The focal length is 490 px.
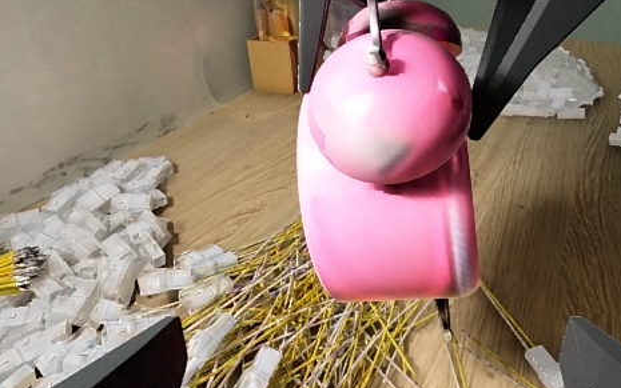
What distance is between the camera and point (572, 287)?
309mm

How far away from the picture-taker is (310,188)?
0.15 m

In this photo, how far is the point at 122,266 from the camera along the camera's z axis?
33.5 centimetres

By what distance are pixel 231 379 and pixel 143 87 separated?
32.7 cm

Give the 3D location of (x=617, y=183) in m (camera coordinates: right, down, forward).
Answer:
(0.273, -0.009, 0.403)

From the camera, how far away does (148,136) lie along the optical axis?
1.723 feet

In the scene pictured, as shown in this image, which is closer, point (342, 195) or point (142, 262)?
point (342, 195)

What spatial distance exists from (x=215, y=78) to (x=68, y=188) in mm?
232

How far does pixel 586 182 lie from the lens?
1.340 ft

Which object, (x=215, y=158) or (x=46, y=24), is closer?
(x=46, y=24)

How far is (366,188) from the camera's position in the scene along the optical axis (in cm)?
14.6

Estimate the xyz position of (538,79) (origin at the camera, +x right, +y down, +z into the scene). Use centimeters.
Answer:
(25.8, -13.0, 51.7)

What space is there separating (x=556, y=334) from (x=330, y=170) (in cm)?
21.2

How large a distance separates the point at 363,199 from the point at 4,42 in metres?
0.36

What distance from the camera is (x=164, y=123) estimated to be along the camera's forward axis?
53.8 centimetres

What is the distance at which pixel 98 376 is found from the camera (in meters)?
0.09

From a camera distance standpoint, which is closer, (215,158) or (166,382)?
(166,382)

